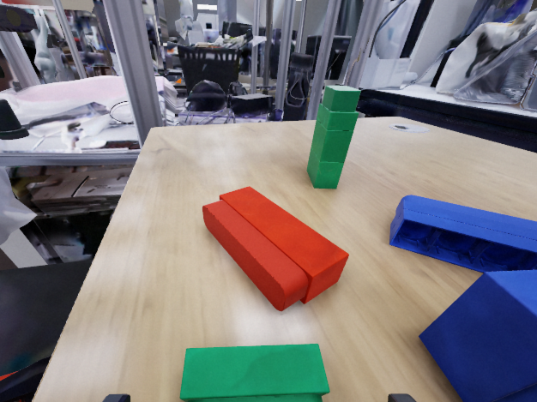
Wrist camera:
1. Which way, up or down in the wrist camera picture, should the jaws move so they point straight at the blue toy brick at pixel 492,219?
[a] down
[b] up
b
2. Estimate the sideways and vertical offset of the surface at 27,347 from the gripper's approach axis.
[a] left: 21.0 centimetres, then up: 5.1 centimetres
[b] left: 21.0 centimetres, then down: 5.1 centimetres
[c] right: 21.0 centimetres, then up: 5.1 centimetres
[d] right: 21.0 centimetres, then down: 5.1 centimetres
b
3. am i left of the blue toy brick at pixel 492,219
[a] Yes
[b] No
a
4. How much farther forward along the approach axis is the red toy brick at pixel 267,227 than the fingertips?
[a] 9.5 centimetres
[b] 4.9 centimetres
a
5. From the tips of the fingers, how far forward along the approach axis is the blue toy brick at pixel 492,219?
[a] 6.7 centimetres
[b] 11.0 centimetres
b
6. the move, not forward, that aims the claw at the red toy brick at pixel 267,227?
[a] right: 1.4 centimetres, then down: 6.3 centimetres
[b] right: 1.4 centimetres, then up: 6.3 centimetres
b
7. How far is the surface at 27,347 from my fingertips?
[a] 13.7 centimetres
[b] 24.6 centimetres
b
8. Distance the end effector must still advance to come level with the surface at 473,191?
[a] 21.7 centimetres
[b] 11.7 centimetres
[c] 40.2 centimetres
a
